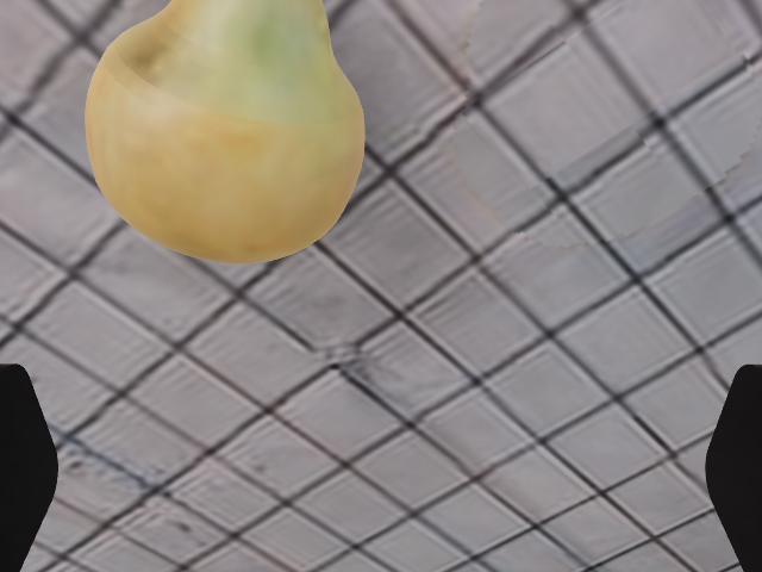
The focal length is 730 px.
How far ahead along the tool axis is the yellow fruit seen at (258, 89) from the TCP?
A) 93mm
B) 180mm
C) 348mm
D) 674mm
A)

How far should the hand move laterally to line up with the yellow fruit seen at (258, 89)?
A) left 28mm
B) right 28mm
A)

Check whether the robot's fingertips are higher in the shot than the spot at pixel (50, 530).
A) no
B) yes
B)

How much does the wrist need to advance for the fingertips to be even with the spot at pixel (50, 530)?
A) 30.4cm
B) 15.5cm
B)

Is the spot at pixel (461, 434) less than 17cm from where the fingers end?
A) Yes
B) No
B)

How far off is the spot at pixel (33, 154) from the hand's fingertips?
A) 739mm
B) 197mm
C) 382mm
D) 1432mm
B)

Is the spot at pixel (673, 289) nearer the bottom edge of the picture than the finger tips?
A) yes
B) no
B)

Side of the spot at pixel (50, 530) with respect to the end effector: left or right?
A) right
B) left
B)

